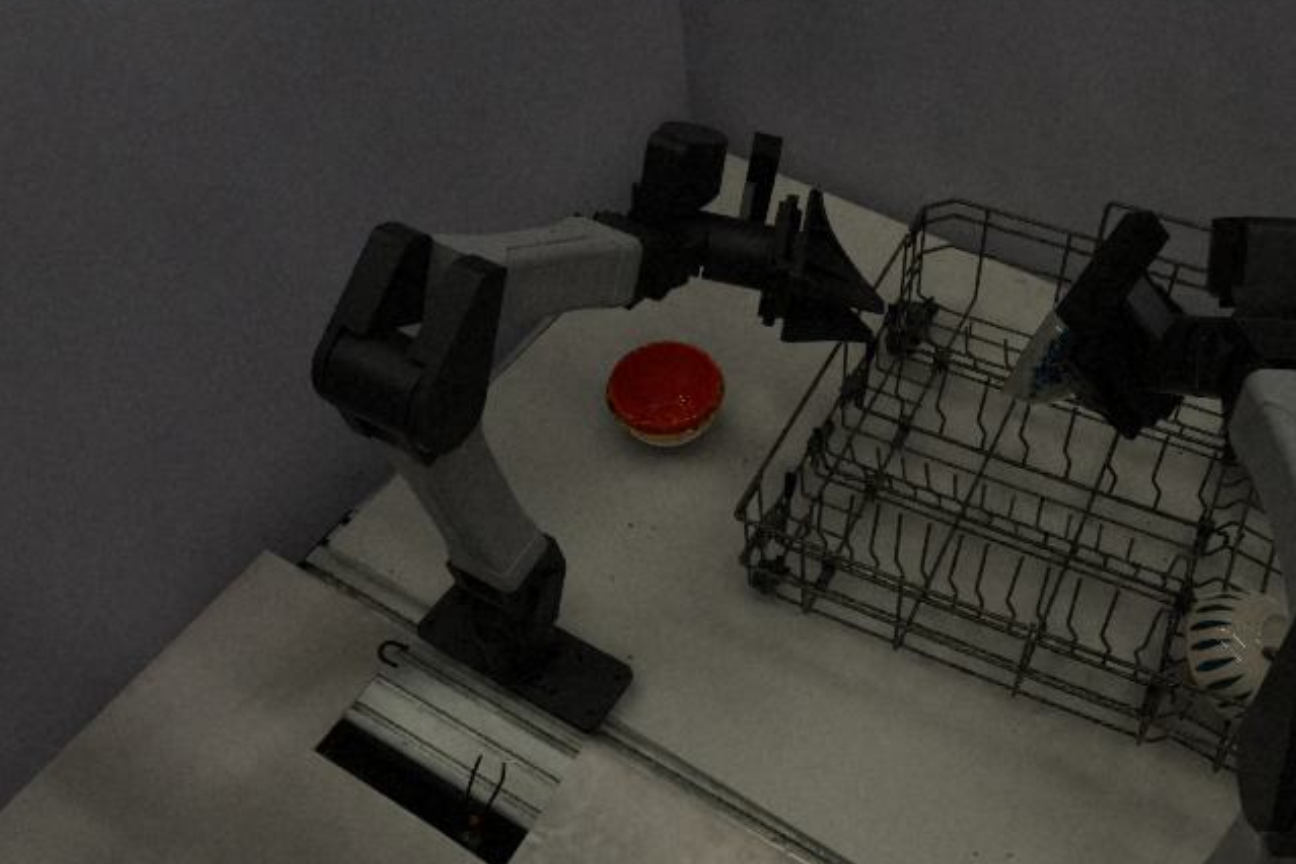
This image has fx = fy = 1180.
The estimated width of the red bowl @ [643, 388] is 0.111 meters.
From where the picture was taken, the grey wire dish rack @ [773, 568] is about 1.091 meters away.
